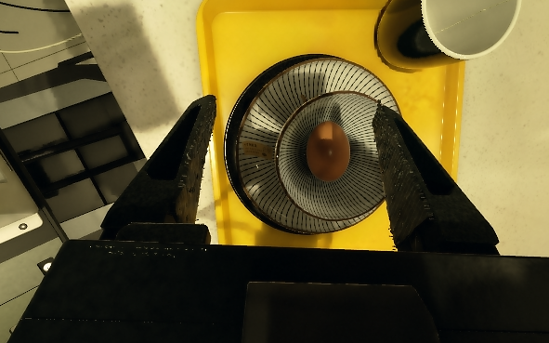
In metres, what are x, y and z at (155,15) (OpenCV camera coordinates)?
(-0.121, -0.159, 0.270)

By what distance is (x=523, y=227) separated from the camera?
0.377m

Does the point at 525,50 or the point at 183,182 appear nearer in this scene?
the point at 183,182

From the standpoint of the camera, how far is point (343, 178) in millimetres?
282

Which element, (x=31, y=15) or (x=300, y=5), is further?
(x=31, y=15)

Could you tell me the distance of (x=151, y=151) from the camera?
0.293 m

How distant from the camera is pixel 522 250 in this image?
384 millimetres

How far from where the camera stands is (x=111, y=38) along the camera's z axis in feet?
0.883

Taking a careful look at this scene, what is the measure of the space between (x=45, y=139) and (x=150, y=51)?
2.574 ft

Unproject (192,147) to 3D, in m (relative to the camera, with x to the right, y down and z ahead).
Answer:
(-0.027, -0.008, 0.089)

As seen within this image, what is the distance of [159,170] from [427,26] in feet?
0.743

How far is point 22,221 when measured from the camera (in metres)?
0.357

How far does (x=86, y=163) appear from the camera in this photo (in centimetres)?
85.7

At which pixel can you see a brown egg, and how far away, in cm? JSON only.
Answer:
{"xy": [320, 154], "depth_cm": 24.4}

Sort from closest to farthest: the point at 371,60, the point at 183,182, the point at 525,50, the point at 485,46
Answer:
the point at 183,182 → the point at 485,46 → the point at 371,60 → the point at 525,50

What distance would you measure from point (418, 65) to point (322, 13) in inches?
4.56

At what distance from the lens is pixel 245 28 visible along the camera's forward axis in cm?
28.0

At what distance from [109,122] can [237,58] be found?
0.742m
